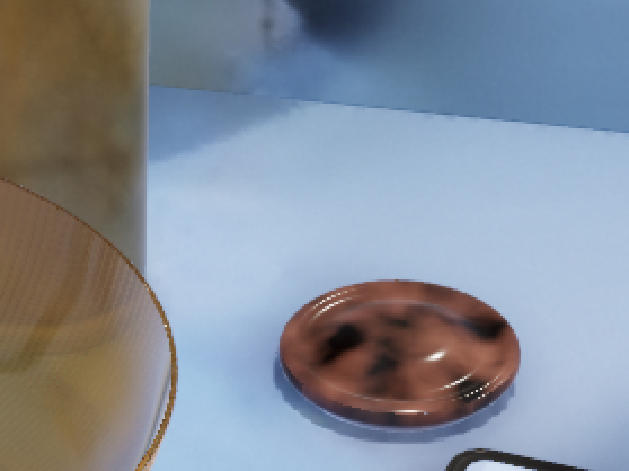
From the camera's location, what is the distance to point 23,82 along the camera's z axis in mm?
2221

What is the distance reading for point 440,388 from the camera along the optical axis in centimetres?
224.5

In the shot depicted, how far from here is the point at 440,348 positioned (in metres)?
2.256

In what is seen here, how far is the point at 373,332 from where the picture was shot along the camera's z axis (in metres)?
2.262

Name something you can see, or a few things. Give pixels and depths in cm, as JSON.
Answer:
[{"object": "reddish-brown oval disc", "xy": [472, 357], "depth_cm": 225.8}]
